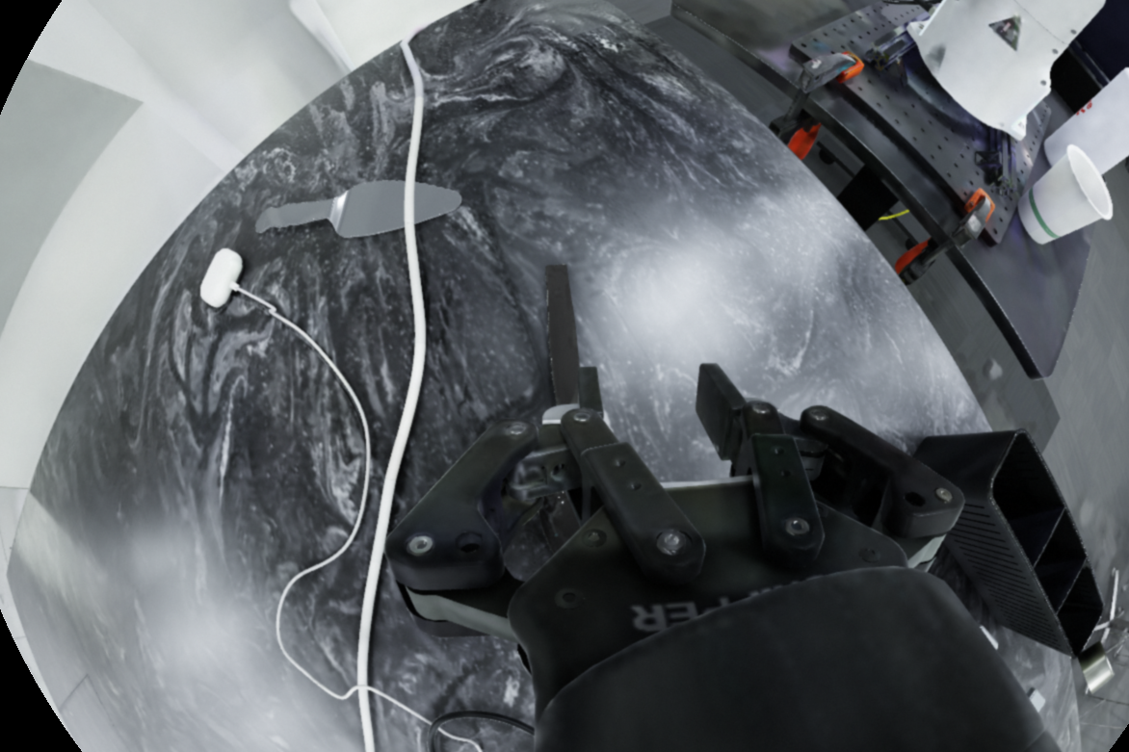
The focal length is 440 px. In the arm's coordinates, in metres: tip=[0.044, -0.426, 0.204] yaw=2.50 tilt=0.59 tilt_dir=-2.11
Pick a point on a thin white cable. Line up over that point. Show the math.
Thin white cable: at (293, 580)
Where the gripper would land: (628, 412)
Error right in the image ≈ -0.279 m
Error up in the image ≈ -0.140 m
Image right, in the arm's axes = (cos(yaw), sin(yaw)) = (cos(2.50), sin(2.50)) = (-0.801, 0.598)
Image up, in the arm's axes = (-sin(yaw), cos(yaw)) = (-0.598, -0.801)
Move = error right * image right + error up * image up = -0.279 * (-0.801, 0.598) + (-0.140) * (-0.598, -0.801) = (0.307, -0.055) m
Goal = tip + move = (0.044, -0.426) + (0.307, -0.055) = (0.351, -0.481) m
Distance to move = sqrt(0.307^2 + (-0.055)^2) = 0.312 m
Lined up to begin with (within 0.02 m)? 0.312 >= 0.02, so no
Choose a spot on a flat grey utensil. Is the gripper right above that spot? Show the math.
Flat grey utensil: at (354, 216)
Where the gripper would land: (628, 412)
Error right in the image ≈ -0.238 m
Error up in the image ≈ 0.182 m
Image right, in the arm's axes = (cos(yaw), sin(yaw)) = (cos(2.50), sin(2.50)) = (-0.801, 0.598)
Image up, in the arm's axes = (-sin(yaw), cos(yaw)) = (-0.598, -0.801)
Move = error right * image right + error up * image up = -0.238 * (-0.801, 0.598) + 0.182 * (-0.598, -0.801) = (0.082, -0.288) m
Goal = tip + move = (0.044, -0.426) + (0.082, -0.288) = (0.126, -0.714) m
Distance to move = sqrt(0.082^2 + (-0.288)^2) = 0.299 m
Lined up (within 0.02 m)? 0.299 >= 0.02, so no
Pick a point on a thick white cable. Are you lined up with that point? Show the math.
Thick white cable: at (410, 252)
Where the gripper would land: (628, 412)
Error right in the image ≈ -0.169 m
Error up in the image ≈ 0.132 m
Image right, in the arm's axes = (cos(yaw), sin(yaw)) = (cos(2.50), sin(2.50)) = (-0.801, 0.598)
Image up, in the arm's axes = (-sin(yaw), cos(yaw)) = (-0.598, -0.801)
Move = error right * image right + error up * image up = -0.169 * (-0.801, 0.598) + 0.132 * (-0.598, -0.801) = (0.056, -0.207) m
Goal = tip + move = (0.044, -0.426) + (0.056, -0.207) = (0.100, -0.633) m
Distance to move = sqrt(0.056^2 + (-0.207)^2) = 0.214 m
Lined up (within 0.02 m)? 0.214 >= 0.02, so no
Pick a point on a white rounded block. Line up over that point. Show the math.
White rounded block: at (221, 268)
Where the gripper would land: (628, 412)
Error right in the image ≈ -0.394 m
Error up in the image ≈ 0.145 m
Image right, in the arm's axes = (cos(yaw), sin(yaw)) = (cos(2.50), sin(2.50)) = (-0.801, 0.598)
Image up, in the arm's axes = (-sin(yaw), cos(yaw)) = (-0.598, -0.801)
Move = error right * image right + error up * image up = -0.394 * (-0.801, 0.598) + 0.145 * (-0.598, -0.801) = (0.229, -0.352) m
Goal = tip + move = (0.044, -0.426) + (0.229, -0.352) = (0.273, -0.778) m
Distance to move = sqrt(0.229^2 + (-0.352)^2) = 0.420 m
Lined up to begin with (within 0.02 m)? 0.420 >= 0.02, so no
